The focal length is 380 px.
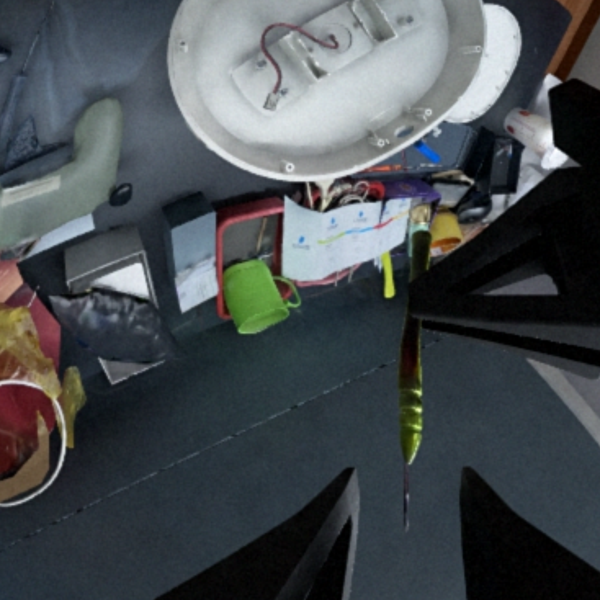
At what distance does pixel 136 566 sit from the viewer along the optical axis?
0.358m

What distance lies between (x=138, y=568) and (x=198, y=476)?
0.151 meters

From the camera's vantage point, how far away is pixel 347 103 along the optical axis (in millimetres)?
257

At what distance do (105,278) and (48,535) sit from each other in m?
0.345

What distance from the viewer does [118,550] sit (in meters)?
0.369

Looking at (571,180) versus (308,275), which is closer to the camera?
(571,180)

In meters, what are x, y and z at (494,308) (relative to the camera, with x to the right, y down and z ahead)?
(0.063, 0.001, 0.112)

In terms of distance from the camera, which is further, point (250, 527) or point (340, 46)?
point (250, 527)

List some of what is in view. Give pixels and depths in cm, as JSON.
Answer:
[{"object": "grey open carton", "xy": [105, 244], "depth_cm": 40.8}, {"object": "black plastic bag", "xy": [120, 319], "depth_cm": 42.2}, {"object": "yellow-green screwdriver", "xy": [412, 353], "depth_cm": 13.2}, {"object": "yellow plastic bag", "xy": [18, 349], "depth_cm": 29.1}, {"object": "white printed leaflet", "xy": [327, 246], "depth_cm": 54.3}]

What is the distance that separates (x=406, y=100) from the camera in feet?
0.855

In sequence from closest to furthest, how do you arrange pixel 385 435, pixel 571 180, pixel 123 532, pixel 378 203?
1. pixel 571 180
2. pixel 123 532
3. pixel 385 435
4. pixel 378 203

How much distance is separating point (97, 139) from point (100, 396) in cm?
38.9

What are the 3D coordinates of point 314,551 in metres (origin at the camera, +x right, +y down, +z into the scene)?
(0.001, 0.048, 0.061)

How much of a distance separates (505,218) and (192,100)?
0.197 meters

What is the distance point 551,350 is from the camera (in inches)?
4.42

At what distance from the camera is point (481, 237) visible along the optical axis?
0.127 m

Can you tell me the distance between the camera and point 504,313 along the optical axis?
108mm

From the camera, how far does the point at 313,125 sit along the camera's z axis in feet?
0.849
